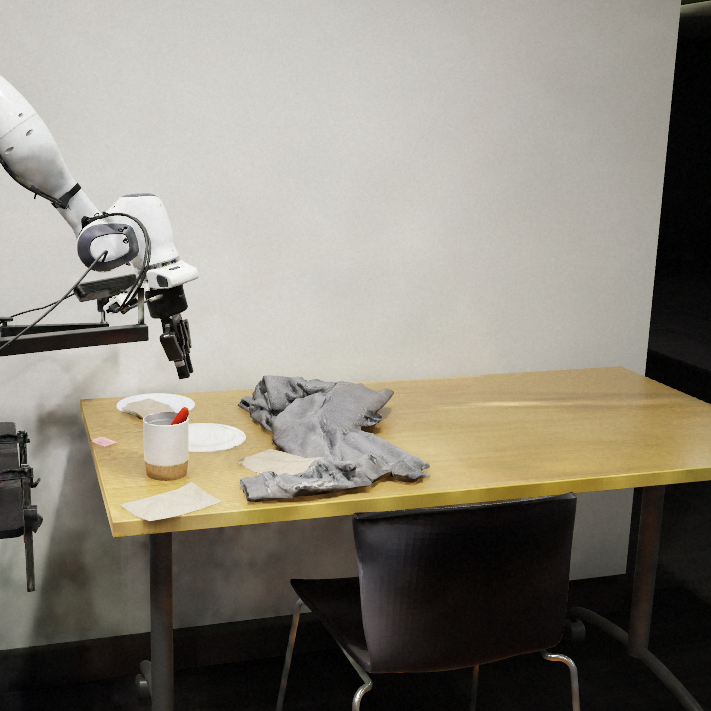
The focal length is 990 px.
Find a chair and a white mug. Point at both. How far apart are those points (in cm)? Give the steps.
Chair: pixel (495, 562), depth ≈ 181.3 cm
White mug: pixel (173, 443), depth ≈ 189.9 cm
Gap across the image ≈ 63.4 cm
Depth gap = 189.9 - 181.3 = 8.6 cm
Straight-line distance = sqrt(gap across the image^2 + depth gap^2) = sqrt(63.4^2 + 8.6^2) = 64.0 cm
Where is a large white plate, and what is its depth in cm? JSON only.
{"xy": [216, 438], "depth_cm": 213.2}
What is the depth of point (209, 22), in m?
2.370
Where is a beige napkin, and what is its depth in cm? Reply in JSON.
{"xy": [191, 498], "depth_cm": 182.7}
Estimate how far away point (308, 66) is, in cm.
245.5
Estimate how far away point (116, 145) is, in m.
2.373
